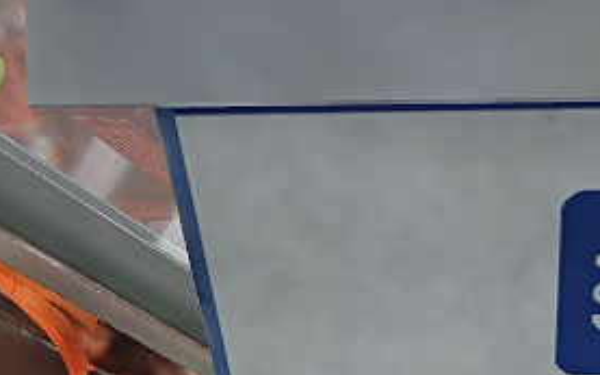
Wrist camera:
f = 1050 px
the narrow white open box located at (369, 118) vs point (178, 42), which is further away
Use a full sentence.
Out of the narrow white open box located at (369, 118) and point (178, 42), the one further from the camera is the narrow white open box located at (369, 118).
what depth is point (590, 337) at
Roughly is fine. Use a full sentence.
Point (590, 337) lies at roughly 13 cm from the camera.
What distance separates point (256, 315) from the camera? Roughly is fine. Use a full sentence.
From the viewpoint of this photo, point (256, 315) is 13 cm away.
Please tell me the depth of point (317, 98) as seen from the camera. Roughly is fine. Use a full sentence.
Point (317, 98) sits 8 cm from the camera.
Guess how far point (161, 85) is from the lens. Roughly is fine. Use a full sentence.
Measured from the camera, point (161, 85) is 8 cm away.
